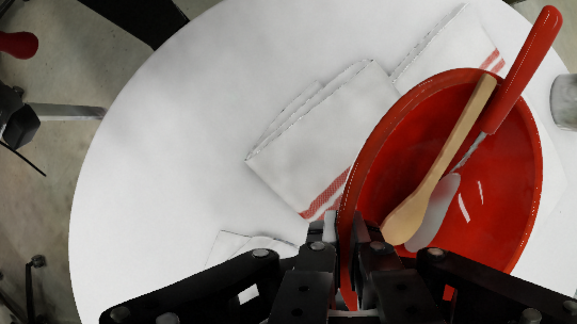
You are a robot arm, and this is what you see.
Prompt: I'm trying to aim at the small silver pot seen at (562, 107) — tell me the sideways and up/down shift. In centimeters, please.
Response: Right: 31.5 cm; up: 7.6 cm.

Prompt: In a straight line, how far is the wooden utensil seen at (401, 219) from the fingertips (centimeters)?
Response: About 5.0 cm.

Prompt: What forward advance puts the fingertips level with the small silver pot seen at (562, 107) (centimeters)?
Response: About 20.2 cm.

